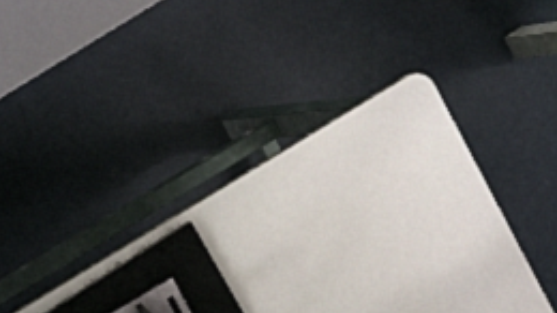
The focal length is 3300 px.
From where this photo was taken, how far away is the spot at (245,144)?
About 505 cm.
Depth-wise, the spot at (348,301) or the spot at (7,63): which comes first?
The spot at (7,63).
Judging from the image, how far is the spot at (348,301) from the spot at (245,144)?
About 53 cm.
